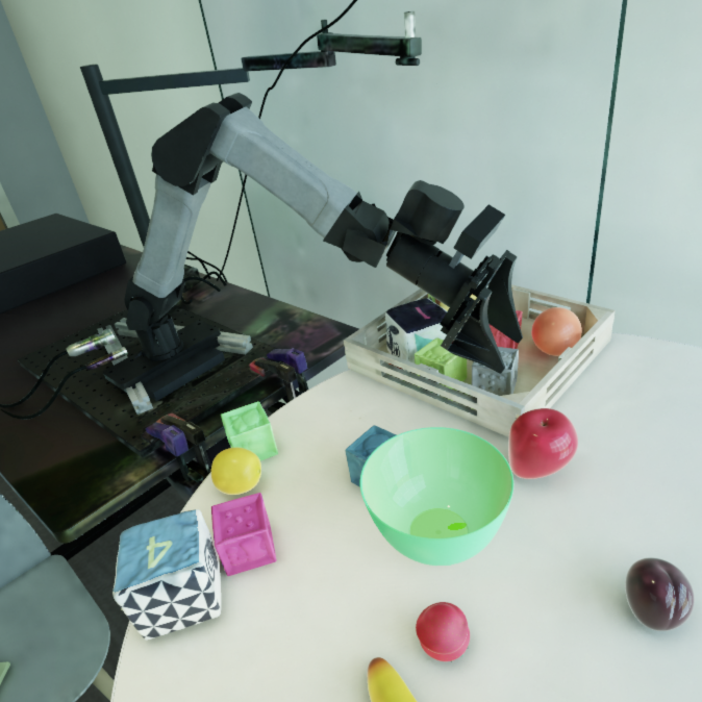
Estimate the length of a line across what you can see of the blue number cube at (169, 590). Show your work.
Actual size ≈ 10.7 cm
Edge pixels: (148, 521), (182, 629)
Size in pixels = sqrt((182 - 148)^2 + (629 - 521)^2) = 113 px
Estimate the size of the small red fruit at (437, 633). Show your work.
Actual size ≈ 4.3 cm
Edge pixels: (419, 640), (467, 624)
Size in pixels = sqrt((467 - 419)^2 + (640 - 624)^2) = 51 px
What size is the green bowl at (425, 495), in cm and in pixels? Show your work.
Actual size ≈ 15.3 cm
Edge pixels: (367, 459), (500, 525)
Size in pixels = sqrt((500 - 367)^2 + (525 - 459)^2) = 148 px
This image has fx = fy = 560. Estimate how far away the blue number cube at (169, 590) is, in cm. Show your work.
Depth = focal length * actual size / size in pixels = 560 * 10.7 / 113 = 53.0 cm
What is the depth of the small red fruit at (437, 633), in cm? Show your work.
Depth = focal length * actual size / size in pixels = 560 * 4.3 / 51 = 47.2 cm
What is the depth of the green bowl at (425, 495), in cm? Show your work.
Depth = focal length * actual size / size in pixels = 560 * 15.3 / 148 = 57.9 cm
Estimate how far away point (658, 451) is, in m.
0.67
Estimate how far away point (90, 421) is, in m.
0.91
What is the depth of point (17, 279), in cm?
129.9
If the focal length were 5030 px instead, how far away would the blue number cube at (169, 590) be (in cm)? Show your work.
Depth = focal length * actual size / size in pixels = 5030 * 10.7 / 113 = 476.3 cm
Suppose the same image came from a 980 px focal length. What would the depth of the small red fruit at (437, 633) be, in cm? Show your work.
Depth = focal length * actual size / size in pixels = 980 * 4.3 / 51 = 82.6 cm
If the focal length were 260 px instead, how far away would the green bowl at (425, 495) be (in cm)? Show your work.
Depth = focal length * actual size / size in pixels = 260 * 15.3 / 148 = 26.9 cm
